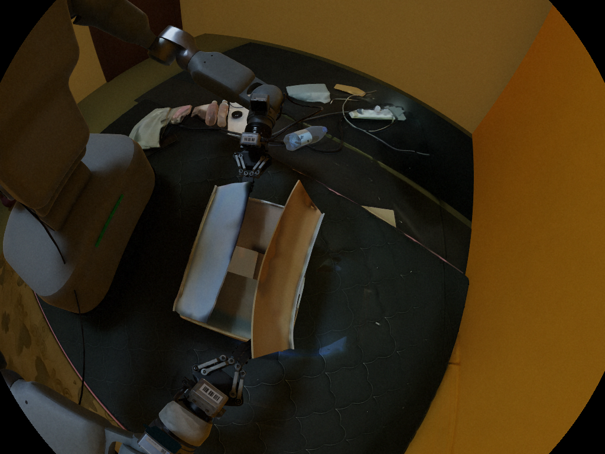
Checking the white power strip at 365,115 against the clear water bottle at 311,138, the farther from the camera turns out to be the white power strip.
The camera sees the crumpled pink wrapping at 175,119 at a depth of 88.4 centimetres.
In camera coordinates, the dark flat rectangular slab at 164,140 has a depth of 85.8 centimetres.
From the lens, the pale blue cloth at 305,90 is about 119.2 centimetres away.
